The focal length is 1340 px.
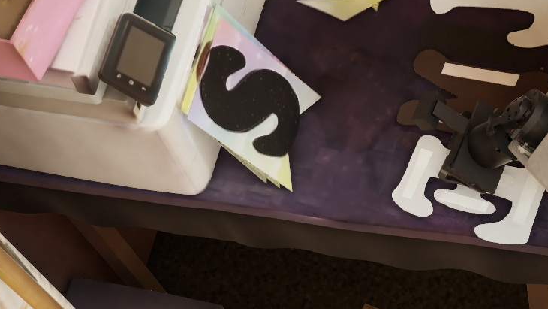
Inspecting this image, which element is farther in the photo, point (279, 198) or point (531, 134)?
point (279, 198)

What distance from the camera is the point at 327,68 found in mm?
1884

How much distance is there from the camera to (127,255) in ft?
8.049

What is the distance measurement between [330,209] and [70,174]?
1.214ft

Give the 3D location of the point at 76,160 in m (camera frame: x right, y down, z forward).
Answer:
(-0.264, 0.008, 1.822)

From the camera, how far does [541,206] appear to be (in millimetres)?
1725

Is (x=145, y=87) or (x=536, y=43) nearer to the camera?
(x=145, y=87)

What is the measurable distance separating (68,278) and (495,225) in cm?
99.0

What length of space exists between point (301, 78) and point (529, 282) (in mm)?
425

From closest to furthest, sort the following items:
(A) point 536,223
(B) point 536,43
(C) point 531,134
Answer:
(C) point 531,134, (A) point 536,223, (B) point 536,43

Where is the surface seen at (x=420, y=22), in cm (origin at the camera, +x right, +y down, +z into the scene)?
(20.7, -18.6, 188.4)

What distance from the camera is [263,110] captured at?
177.9 centimetres

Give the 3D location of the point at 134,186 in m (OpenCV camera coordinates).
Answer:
(-0.191, 0.044, 1.855)

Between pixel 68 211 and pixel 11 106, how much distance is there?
333 mm

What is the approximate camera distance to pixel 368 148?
181.5 cm

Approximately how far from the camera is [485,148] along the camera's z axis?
1.621 meters

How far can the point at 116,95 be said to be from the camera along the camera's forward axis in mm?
1624

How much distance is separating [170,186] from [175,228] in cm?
16.8

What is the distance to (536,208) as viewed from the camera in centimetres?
170.0

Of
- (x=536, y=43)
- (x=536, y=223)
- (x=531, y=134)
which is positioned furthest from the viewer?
(x=536, y=43)

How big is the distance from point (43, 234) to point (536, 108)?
1.070 metres

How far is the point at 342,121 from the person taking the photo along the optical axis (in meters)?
1.841

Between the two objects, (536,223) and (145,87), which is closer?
(145,87)
